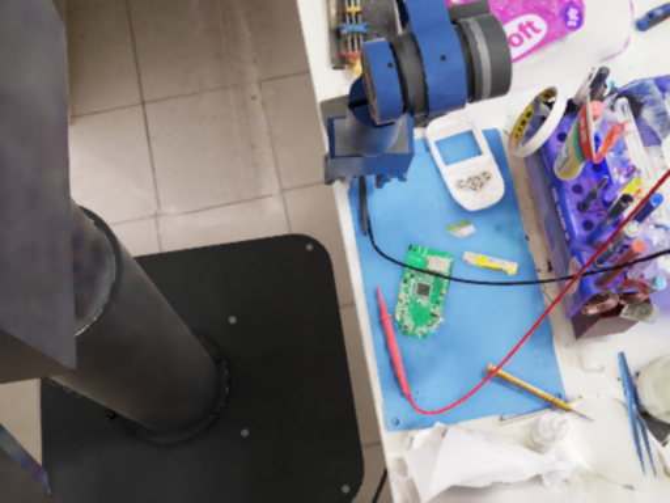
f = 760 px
(1) If I drew a straight line from the blue mat at x=452, y=373 to the green circuit board at x=420, y=303, how long would it be?
Solution: Approximately 8.7 centimetres.
(2) Work out which of the spot at pixel x=207, y=303 and the blue mat at x=452, y=373 is closer to the camera.
Solution: The blue mat at x=452, y=373, I think.
(3) How far is the white tissue at x=486, y=463 from me, looking through this camera?
Solution: It's roughly 76.3 centimetres from the lens.
(4) Is the distance from the camera to the spot at pixel x=261, y=461 greater than the distance to the red multimeter probe at x=394, y=351? Return a boolean.
Solution: True
